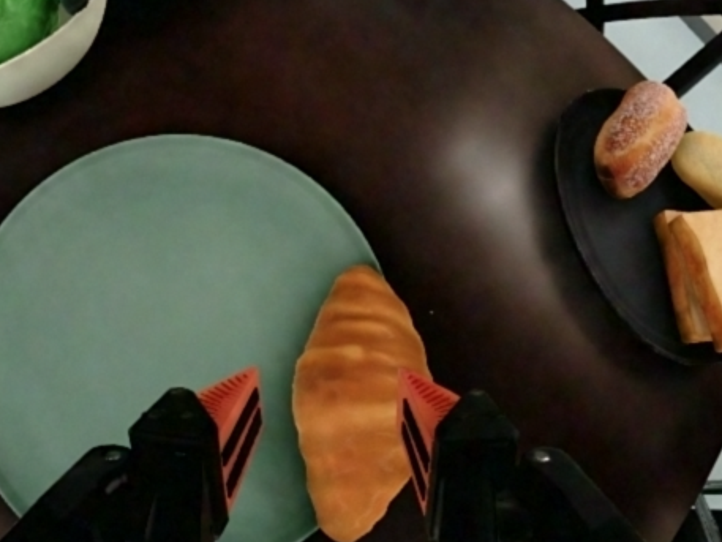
In the pointing direction, the distance still to close between the jaws and the sugared bread roll @ <637, 149> is 14 centimetres.
To center the sugared bread roll @ <637, 149> on the tool axis, the gripper moves 23 centimetres right and 13 centimetres up.
To line the gripper up with the point at <444, 248>, it needs to move 7 centimetres right.
